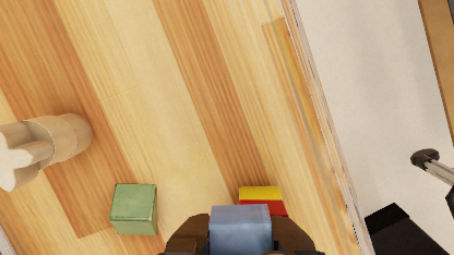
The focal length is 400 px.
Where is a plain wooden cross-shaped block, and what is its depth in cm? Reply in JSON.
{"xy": [19, 162], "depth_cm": 20.2}
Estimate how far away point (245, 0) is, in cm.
26.1
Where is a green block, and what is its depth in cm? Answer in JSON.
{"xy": [135, 217], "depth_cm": 27.9}
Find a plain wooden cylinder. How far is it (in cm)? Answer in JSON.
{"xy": [55, 128], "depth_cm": 23.3}
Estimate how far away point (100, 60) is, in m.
0.271
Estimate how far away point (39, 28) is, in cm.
26.6
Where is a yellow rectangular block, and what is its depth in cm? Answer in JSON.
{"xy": [247, 194], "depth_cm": 27.6}
